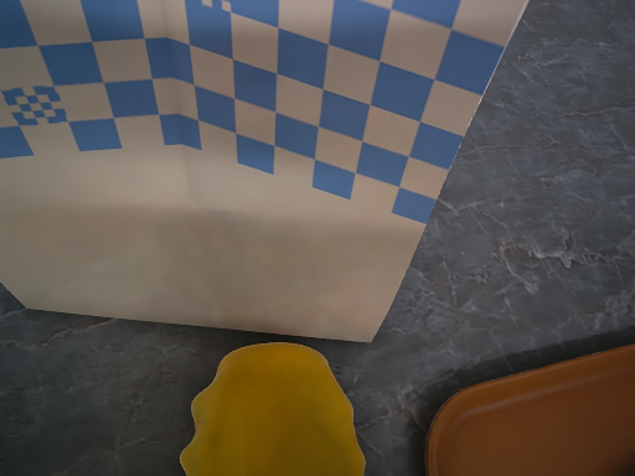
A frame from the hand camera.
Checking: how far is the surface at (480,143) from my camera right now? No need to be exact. 11 in
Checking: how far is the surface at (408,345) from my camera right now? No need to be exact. 9 in
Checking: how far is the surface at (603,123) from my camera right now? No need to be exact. 12 in
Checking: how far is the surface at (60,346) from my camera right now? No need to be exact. 8 in
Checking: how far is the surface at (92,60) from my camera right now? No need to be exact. 5 in
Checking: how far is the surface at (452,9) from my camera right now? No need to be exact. 3 in
